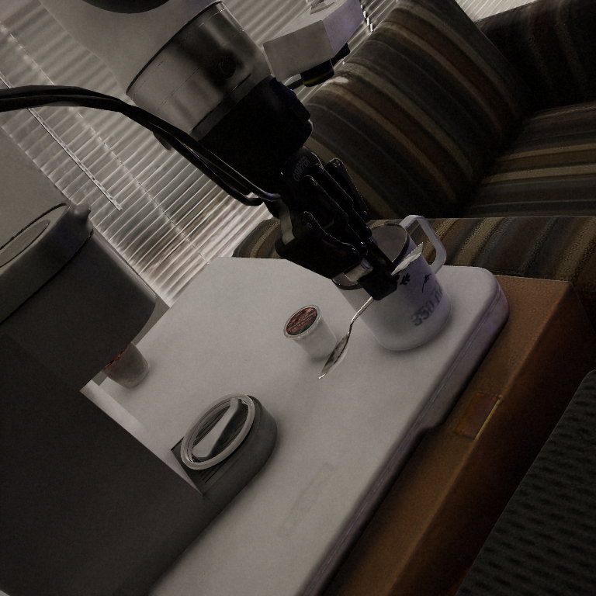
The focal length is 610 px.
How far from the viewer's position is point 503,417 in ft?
1.843

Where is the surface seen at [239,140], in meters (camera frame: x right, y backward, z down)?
(-0.038, -0.395, -0.101)

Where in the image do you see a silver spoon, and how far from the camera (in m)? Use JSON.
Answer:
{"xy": [341, 353], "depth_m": 0.501}

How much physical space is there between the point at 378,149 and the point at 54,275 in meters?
0.768

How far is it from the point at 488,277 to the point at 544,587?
300 mm

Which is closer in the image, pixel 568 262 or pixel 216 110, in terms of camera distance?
pixel 216 110

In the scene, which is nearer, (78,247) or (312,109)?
(78,247)

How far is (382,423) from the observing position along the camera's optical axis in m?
0.567

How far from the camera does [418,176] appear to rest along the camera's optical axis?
3.769 feet

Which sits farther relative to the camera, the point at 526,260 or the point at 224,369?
the point at 224,369

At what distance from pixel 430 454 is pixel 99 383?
39.54 inches

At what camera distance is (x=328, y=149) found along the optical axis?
109.5 cm

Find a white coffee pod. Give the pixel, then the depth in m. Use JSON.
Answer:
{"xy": [305, 319], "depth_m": 0.684}

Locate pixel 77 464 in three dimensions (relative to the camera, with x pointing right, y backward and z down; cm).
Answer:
(-18.8, -52.3, 14.2)

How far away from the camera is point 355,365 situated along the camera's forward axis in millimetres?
650

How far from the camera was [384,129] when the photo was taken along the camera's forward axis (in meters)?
1.142

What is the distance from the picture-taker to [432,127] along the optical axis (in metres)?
1.184

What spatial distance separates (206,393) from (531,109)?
39.03 inches

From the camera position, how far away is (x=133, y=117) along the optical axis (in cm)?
30.8
